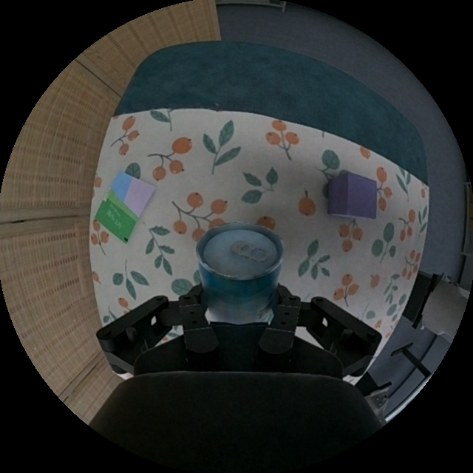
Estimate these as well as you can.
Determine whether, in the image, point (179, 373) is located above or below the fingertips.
below

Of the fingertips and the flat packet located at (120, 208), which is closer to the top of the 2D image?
the flat packet located at (120, 208)

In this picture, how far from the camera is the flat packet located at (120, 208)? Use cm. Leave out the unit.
21.8

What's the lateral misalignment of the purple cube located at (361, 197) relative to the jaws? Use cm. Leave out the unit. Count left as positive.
-14.6

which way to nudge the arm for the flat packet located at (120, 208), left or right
left

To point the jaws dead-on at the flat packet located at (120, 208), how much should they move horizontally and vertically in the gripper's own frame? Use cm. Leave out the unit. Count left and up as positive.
(19.0, 9.1)

